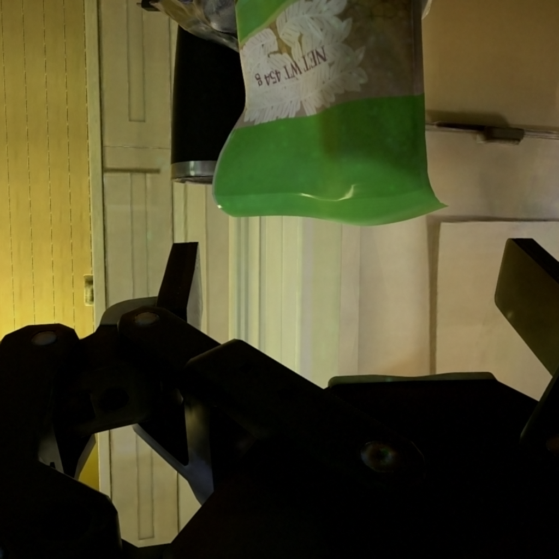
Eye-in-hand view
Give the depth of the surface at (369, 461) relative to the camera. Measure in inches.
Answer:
3.0 inches
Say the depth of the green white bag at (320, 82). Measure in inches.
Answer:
7.6 inches
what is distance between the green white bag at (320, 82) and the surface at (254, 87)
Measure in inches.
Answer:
2.0 inches
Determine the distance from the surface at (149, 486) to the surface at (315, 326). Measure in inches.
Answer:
49.6 inches
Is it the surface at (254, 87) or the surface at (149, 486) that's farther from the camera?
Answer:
The surface at (149, 486)
